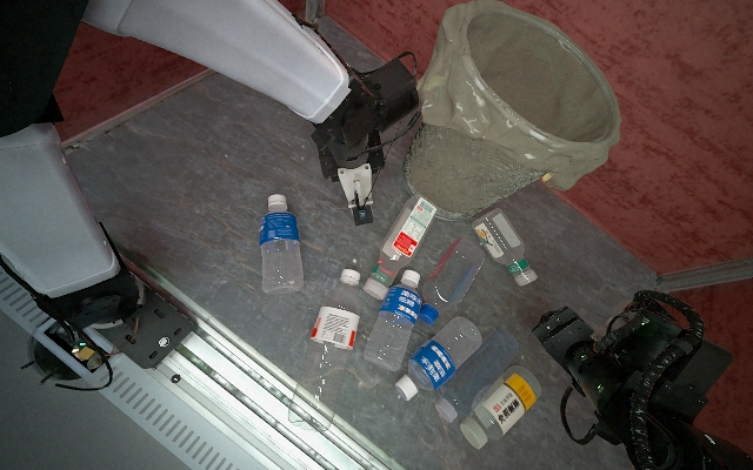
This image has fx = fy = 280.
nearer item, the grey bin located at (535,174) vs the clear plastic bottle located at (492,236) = grey bin
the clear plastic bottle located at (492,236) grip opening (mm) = 68
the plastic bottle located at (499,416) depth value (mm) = 434
